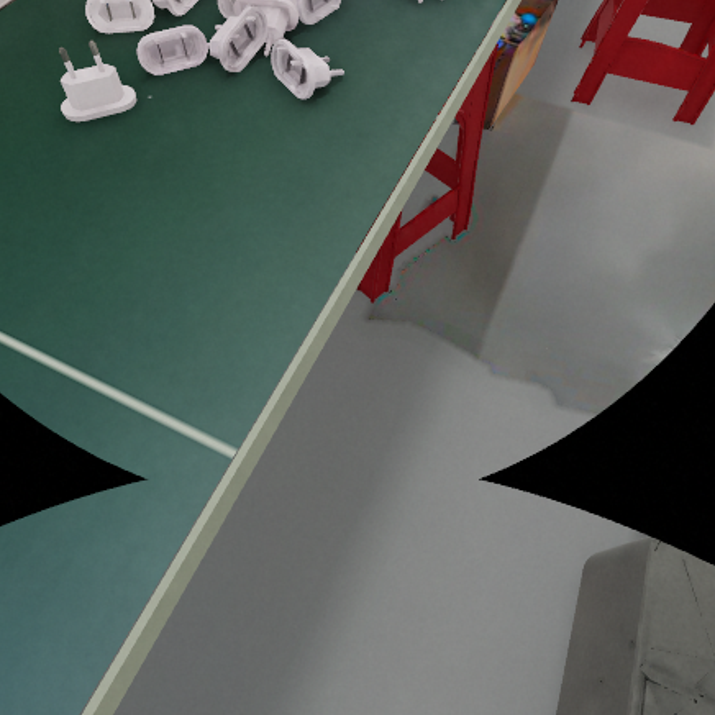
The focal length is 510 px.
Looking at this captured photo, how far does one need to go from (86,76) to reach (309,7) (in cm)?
17.5

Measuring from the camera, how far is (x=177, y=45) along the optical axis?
0.348 m

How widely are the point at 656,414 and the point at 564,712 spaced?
2.998 feet

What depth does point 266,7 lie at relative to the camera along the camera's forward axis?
36.4 cm

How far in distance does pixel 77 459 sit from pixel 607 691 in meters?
0.825

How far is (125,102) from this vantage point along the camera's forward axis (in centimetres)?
32.4

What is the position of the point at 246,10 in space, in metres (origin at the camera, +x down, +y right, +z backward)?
(-0.231, -0.076, -0.341)

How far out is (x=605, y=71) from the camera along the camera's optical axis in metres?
1.491

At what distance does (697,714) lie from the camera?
61.1 cm

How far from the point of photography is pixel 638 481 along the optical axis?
18 millimetres

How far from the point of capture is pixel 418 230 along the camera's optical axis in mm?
1113

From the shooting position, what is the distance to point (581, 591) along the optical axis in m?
0.834

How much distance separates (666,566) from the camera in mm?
689

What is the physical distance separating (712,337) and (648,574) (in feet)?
2.634

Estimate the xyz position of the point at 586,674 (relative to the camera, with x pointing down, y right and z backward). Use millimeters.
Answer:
(433, 305, -721)

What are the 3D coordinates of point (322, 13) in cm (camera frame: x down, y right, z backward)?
(-25.9, -3.0, -39.1)
